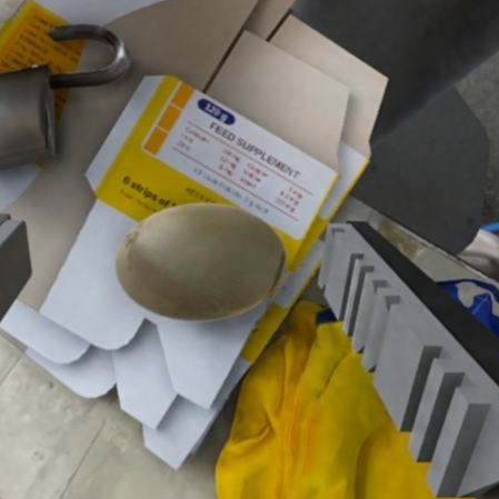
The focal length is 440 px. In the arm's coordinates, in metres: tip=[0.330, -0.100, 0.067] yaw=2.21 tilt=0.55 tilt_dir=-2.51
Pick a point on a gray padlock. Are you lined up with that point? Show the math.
Gray padlock: pixel (8, 128)
Going straight down, the gripper lands at: (179, 276)
Offset right in the image ≈ -0.080 m
Offset up in the image ≈ 0.068 m
Image right, in the arm's axes = (cos(yaw), sin(yaw)) = (cos(2.21), sin(2.21)) = (-0.597, 0.803)
Image up, in the arm's axes = (-sin(yaw), cos(yaw)) = (-0.803, -0.597)
Move = offset right × image right + offset up × image up = -0.080 × (-0.597, 0.803) + 0.068 × (-0.803, -0.597) = (-0.007, -0.105) m
Target = tip + move = (0.330, -0.100) + (-0.007, -0.105) = (0.323, -0.205) m
Distance to move = √((-0.007)² + (-0.105)²) = 0.105 m
Lined up (within 0.02 m)? 0.105 ≥ 0.02, so no
